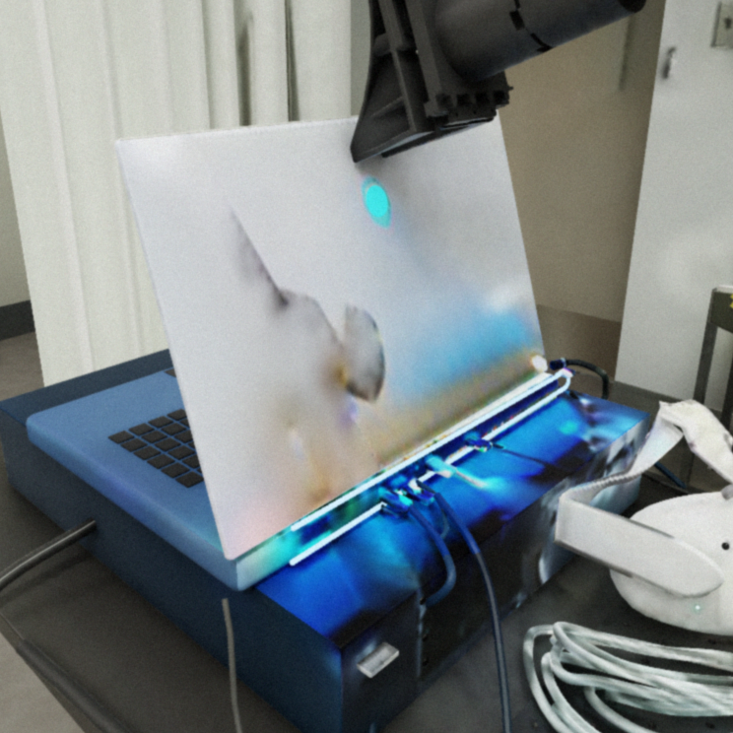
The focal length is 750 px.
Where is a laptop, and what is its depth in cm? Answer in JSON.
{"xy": [383, 323], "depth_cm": 55.6}
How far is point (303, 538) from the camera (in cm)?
49.4
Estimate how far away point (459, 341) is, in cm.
62.0
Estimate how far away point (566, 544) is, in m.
0.540
